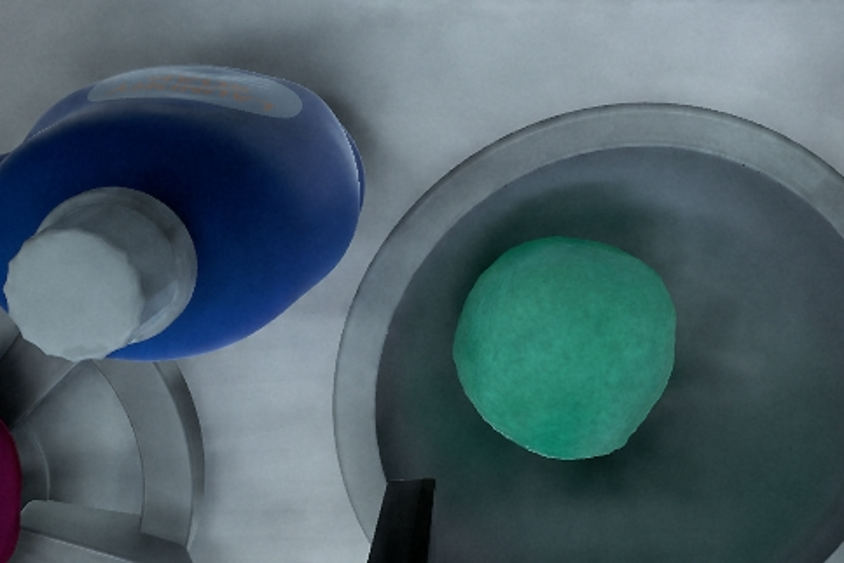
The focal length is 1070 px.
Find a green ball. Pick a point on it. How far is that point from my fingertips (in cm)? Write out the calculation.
Where the fingertips would meet: at (689, 506), depth ~ 16.7 cm
Green ball: at (558, 357), depth ~ 29.2 cm
Ahead = object depth - fingertip depth = 29.2 - 16.7 = 12.5 cm
Right of the fingertips ~ -1.4 cm
Down from the fingertips ~ -1.0 cm
Distance = sqrt(ahead**2 + right**2 + down**2) = sqrt(12.5**2 + (-1.4)**2 + (-1.0)**2) = 12.6 cm
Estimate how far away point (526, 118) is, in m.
0.274
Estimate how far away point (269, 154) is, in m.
0.192
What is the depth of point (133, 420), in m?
0.273
